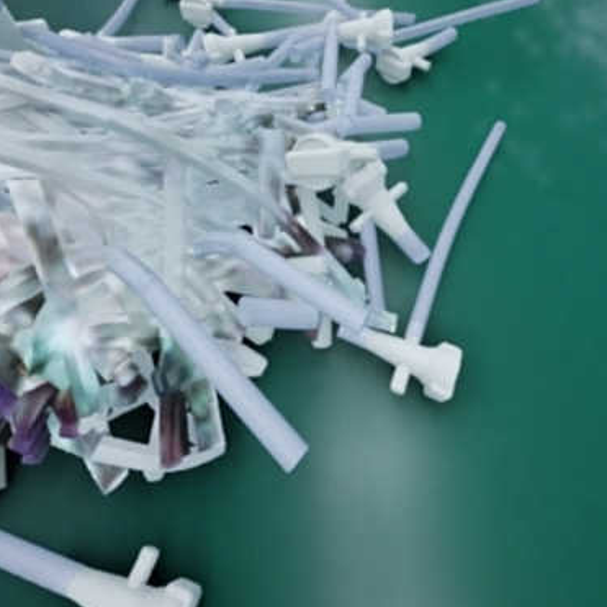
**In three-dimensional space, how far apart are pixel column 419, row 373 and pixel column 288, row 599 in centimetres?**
About 5.0 centimetres, straight-line.

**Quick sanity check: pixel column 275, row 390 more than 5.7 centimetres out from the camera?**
yes

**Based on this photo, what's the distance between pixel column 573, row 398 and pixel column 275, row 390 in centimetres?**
It's about 7.2 centimetres.

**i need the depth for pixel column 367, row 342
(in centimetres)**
Its depth is about 8.2 centimetres.

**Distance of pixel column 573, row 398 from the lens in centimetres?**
It's roughly 7.7 centimetres from the lens.

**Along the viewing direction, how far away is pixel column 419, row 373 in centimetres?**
Depth: 7.9 centimetres.

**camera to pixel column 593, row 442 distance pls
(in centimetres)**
I'd estimate 7.3 centimetres.

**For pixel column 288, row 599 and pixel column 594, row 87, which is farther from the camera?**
Pixel column 594, row 87 is further away.

